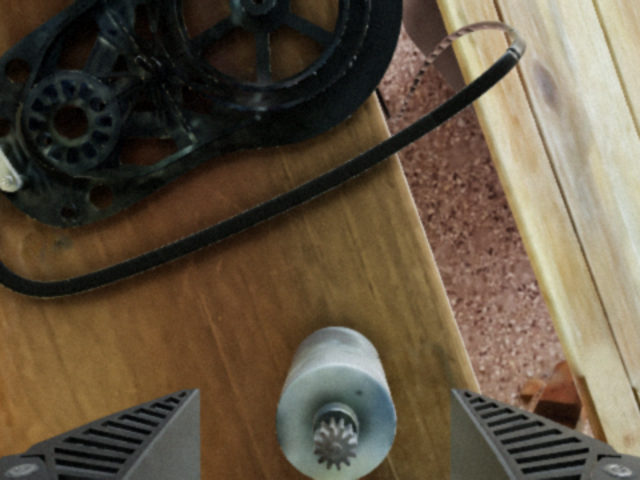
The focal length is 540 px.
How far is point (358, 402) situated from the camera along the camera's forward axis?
156mm

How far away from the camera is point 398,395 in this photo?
21.9cm

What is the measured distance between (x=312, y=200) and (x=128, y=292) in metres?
0.084

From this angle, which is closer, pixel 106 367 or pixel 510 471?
pixel 510 471

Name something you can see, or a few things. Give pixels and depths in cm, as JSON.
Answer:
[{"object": "long black cord", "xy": [320, 184], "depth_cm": 21.2}, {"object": "silver electric motor", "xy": [340, 443], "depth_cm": 14.0}]

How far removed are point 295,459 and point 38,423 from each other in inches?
5.01

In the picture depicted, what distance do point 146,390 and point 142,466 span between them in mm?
120

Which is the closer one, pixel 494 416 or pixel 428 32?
pixel 494 416

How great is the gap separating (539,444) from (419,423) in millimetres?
110

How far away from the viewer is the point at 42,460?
0.110m

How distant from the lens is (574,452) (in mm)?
110

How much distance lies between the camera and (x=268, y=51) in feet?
0.700

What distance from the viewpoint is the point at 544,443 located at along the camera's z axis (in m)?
0.114

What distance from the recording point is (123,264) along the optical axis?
215 millimetres

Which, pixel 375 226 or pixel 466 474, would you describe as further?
pixel 375 226

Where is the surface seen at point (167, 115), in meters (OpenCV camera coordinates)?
(-0.060, -0.049, 0.215)

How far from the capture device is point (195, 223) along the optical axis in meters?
0.220

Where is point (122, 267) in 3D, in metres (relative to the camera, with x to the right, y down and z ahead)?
(-0.078, 0.011, 0.215)
